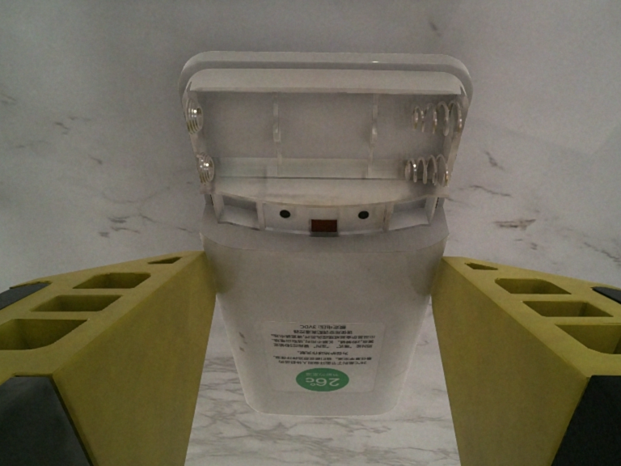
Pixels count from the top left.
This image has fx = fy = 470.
Work out how far the white remote control at x=289, y=235 is from the camera's viewpoint. Say it as you would aloud.
Answer: ten centimetres
please estimate depth for the spot at pixel x=618, y=29
Say it as you would aloud.
Answer: thirteen centimetres
What's the depth to the spot at pixel x=601, y=303? Say it as you would aloud.
Answer: seven centimetres
how far is the spot at pixel x=456, y=233 from the white remote control at x=289, y=235 in real life
Say it as you would aloud.
Answer: ten centimetres
Estimate the extra distance from the camera to the spot at pixel x=13, y=226 compared with the spot at pixel x=52, y=41. Say it as you would aloud.
Answer: five centimetres
Which one is more distant from the lens: the spot at pixel x=274, y=153 or the spot at pixel x=456, y=233?
Answer: the spot at pixel x=456, y=233
Measure the spot at pixel x=96, y=109 to the spot at pixel x=13, y=226, straight line. Say it as you would aloud.
Answer: seven centimetres
